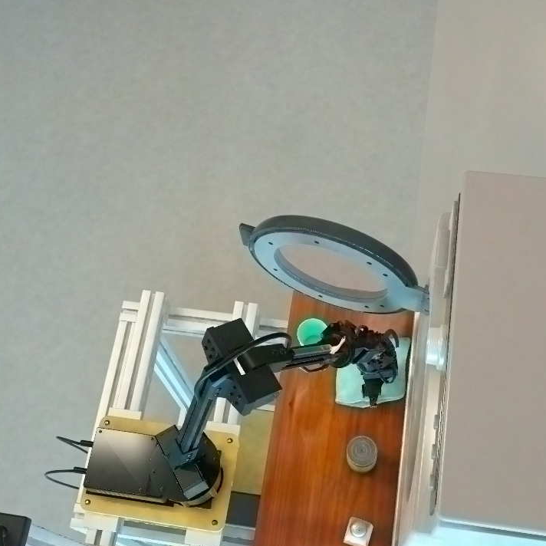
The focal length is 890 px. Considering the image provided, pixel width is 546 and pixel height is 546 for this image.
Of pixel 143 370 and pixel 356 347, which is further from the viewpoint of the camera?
pixel 143 370

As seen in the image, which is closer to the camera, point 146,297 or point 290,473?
point 290,473

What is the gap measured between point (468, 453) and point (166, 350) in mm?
923

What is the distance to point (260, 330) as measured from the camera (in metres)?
1.474

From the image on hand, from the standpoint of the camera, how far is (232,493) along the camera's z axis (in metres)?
1.917

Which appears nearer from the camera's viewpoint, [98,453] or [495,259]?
[495,259]

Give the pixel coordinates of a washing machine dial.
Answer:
(438, 344)

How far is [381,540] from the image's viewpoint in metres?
1.312

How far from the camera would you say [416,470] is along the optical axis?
0.987m

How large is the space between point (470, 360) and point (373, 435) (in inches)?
19.46

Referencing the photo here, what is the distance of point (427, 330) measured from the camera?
1.273 meters

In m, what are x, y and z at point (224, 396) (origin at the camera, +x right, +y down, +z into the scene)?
(-0.057, 0.144, 1.034)

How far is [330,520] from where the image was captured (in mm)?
1329

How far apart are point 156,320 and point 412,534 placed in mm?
611

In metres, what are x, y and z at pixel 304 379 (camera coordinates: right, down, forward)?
(0.049, 0.169, 1.416)

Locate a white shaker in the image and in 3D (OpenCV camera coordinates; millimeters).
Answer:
[358,537], at (120, 372, 1253)

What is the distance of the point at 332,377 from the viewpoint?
4.638 ft

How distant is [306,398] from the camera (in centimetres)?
140.4

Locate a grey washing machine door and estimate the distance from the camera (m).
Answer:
(333, 264), 1.229 m

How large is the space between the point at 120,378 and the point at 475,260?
2.353ft
